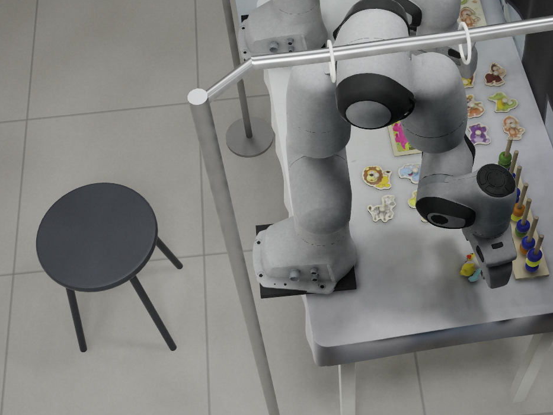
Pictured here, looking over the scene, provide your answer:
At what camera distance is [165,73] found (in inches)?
126.69

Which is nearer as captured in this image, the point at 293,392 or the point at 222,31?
the point at 293,392

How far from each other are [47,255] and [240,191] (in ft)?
2.569

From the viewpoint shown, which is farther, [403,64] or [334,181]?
[334,181]

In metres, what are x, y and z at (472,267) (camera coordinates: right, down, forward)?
(0.410, 0.124, 1.896)

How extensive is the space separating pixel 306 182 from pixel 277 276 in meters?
0.372

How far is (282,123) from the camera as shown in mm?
2157

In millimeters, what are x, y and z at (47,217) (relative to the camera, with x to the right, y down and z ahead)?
(-605, 26, 2403)

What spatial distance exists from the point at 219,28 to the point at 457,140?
77.94 inches

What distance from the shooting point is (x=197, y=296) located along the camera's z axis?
276.2 centimetres

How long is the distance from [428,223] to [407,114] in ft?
2.130

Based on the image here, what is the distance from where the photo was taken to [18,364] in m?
2.693

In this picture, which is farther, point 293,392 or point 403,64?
point 293,392

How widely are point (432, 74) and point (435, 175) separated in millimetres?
325

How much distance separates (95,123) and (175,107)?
0.923 feet

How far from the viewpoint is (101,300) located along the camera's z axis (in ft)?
9.121

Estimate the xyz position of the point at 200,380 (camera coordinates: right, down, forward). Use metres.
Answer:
(-0.219, 0.500, 2.624)

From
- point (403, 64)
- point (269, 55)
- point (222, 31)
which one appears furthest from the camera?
point (222, 31)

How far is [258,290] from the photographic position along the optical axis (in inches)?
108.54

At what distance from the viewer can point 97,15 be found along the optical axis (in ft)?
11.105

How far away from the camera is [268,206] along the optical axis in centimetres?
290.6

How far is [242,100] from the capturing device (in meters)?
2.856

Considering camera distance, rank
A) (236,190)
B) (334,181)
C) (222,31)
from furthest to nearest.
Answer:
(222,31), (236,190), (334,181)
